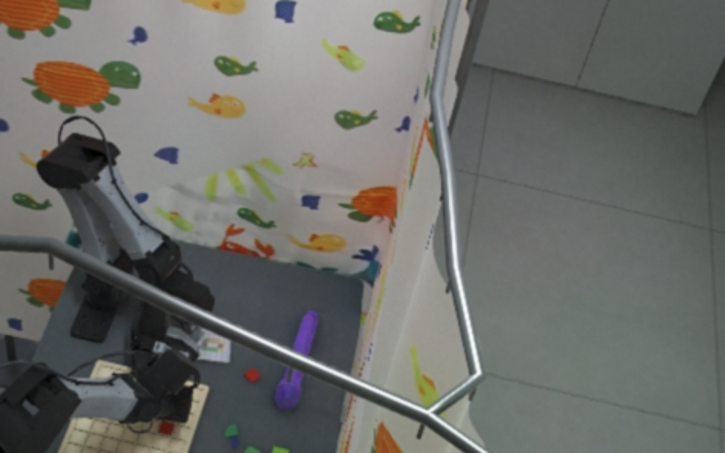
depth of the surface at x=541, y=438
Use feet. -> Roughly 10.3 feet from the viewpoint.
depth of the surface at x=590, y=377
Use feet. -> Roughly 10.9 feet from the viewpoint.
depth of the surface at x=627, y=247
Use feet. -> Roughly 12.1 feet from the viewpoint.
